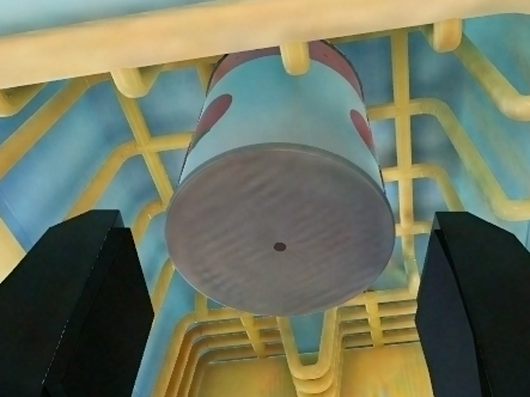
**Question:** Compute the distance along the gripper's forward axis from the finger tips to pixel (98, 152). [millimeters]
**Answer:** 61

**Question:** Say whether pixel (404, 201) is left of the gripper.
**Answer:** no

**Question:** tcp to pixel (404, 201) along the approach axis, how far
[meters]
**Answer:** 0.063

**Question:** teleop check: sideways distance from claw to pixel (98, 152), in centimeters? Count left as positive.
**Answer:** +6.0

